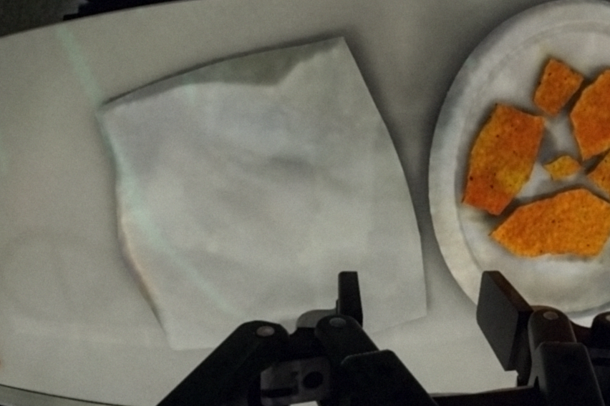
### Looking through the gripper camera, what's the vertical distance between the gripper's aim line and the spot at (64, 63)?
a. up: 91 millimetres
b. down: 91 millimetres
a

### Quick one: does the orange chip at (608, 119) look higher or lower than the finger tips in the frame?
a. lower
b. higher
b

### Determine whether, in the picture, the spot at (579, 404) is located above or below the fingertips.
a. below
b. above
a

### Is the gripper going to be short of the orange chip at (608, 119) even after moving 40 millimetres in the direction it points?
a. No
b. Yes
a

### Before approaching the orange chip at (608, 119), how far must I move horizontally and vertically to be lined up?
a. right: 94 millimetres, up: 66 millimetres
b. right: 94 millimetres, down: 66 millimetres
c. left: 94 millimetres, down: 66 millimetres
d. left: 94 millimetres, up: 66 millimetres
a

